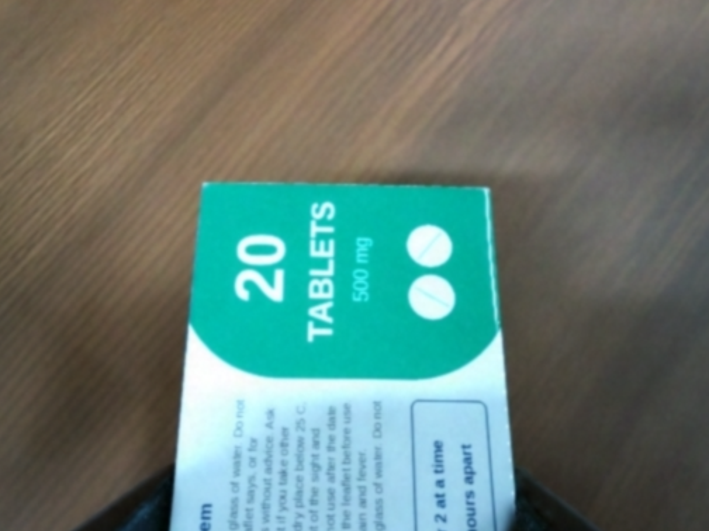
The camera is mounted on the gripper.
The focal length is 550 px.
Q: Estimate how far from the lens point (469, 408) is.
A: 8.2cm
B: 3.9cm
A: A
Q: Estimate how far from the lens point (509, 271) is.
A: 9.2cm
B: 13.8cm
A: B
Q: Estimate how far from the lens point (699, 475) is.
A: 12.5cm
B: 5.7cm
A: A
